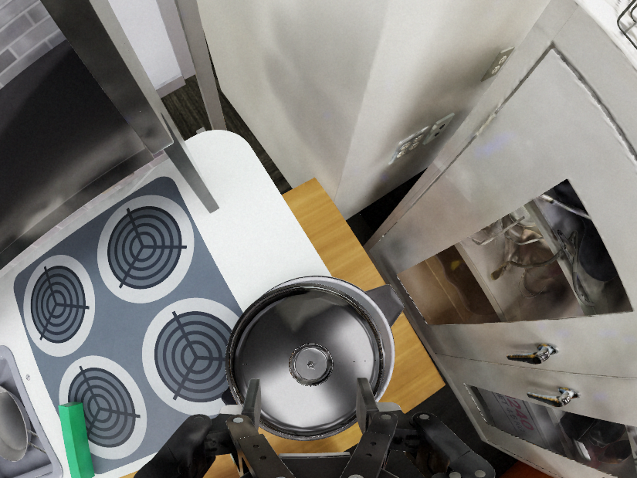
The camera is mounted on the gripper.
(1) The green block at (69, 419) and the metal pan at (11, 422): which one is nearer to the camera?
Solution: Looks like the green block.
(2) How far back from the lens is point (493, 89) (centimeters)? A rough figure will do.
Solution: Maybe 35 cm.
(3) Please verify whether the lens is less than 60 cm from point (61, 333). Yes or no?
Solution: yes
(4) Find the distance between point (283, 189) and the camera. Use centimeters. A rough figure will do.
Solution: Maybe 126 cm.
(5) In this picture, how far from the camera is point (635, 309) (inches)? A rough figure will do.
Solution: Around 11 in.
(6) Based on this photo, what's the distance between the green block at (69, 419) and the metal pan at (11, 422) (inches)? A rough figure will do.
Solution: Somewhere around 9 in.
